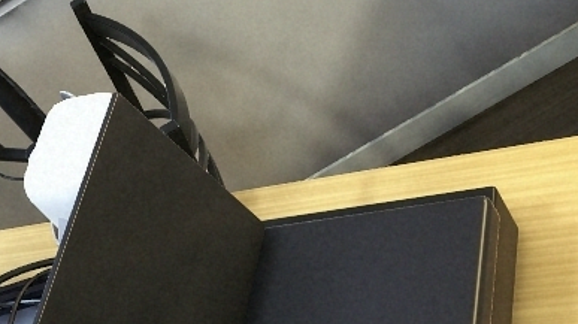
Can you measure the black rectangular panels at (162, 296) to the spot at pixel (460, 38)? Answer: Straight line: 1.62 metres.
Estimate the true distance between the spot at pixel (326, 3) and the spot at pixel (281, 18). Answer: Somewhere around 0.10 metres.
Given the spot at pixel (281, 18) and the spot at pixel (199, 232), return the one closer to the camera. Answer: The spot at pixel (199, 232) sits closer.
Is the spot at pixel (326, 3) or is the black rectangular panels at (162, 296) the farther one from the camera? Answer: It would be the spot at pixel (326, 3).
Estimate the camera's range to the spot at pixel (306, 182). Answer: The depth is 1.38 metres.
